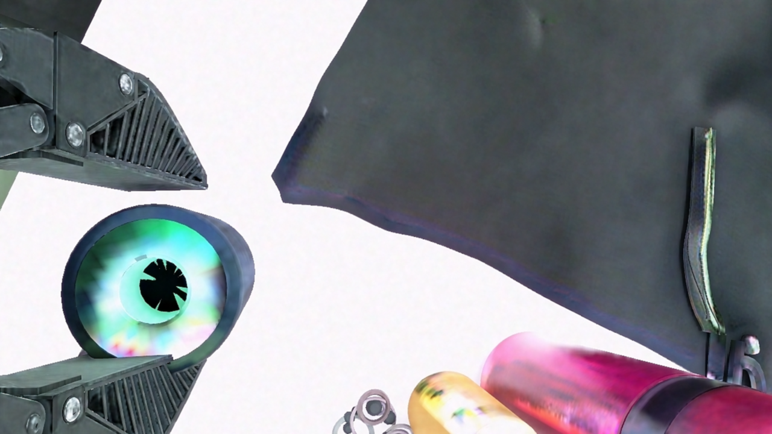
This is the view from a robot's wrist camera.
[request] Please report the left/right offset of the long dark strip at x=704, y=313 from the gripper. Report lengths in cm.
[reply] Right by 25.0cm.
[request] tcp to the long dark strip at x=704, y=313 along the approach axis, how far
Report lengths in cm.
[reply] 28.7cm.
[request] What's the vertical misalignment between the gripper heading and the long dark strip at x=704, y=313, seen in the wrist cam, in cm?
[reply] Down by 3.1cm.
